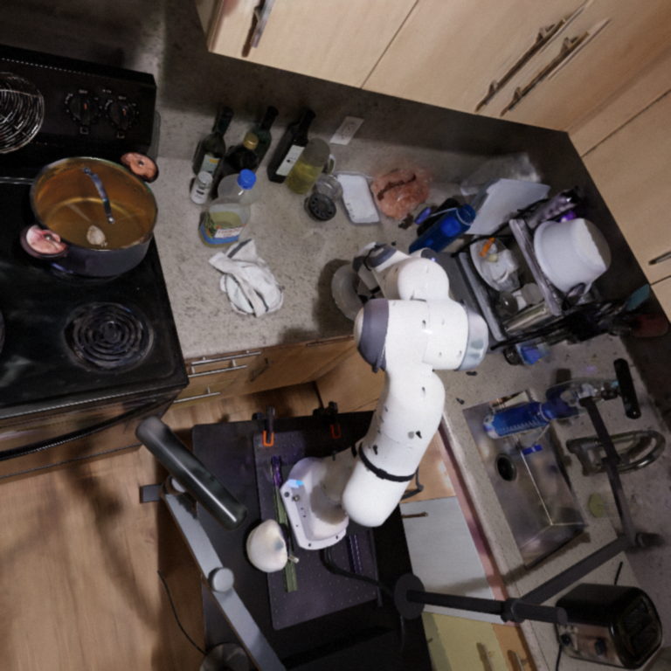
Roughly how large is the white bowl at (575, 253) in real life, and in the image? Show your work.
Real span: about 25.7 cm
Opposite edges: (542, 222), (597, 277)
Span in the image = sqrt((597 - 542)^2 + (277 - 222)^2) = 78 px
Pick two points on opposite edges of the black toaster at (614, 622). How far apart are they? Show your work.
Real span: about 29.4 cm
Opposite edges: (564, 650), (653, 602)
Span in the image = sqrt((653 - 564)^2 + (650 - 602)^2) = 101 px
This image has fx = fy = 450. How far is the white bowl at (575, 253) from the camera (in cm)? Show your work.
Depth = focal length * real span / span in the image = 450 * 25.7 / 78 = 148.3 cm
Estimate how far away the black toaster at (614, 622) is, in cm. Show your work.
Depth = focal length * real span / span in the image = 450 * 29.4 / 101 = 131.0 cm
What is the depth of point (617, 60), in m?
1.080
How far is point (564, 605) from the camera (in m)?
1.352
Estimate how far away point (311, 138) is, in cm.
142.3
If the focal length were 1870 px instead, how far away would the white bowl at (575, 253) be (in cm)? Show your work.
Depth = focal length * real span / span in the image = 1870 * 25.7 / 78 = 616.1 cm
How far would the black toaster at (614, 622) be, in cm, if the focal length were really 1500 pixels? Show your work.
Depth = focal length * real span / span in the image = 1500 * 29.4 / 101 = 436.6 cm
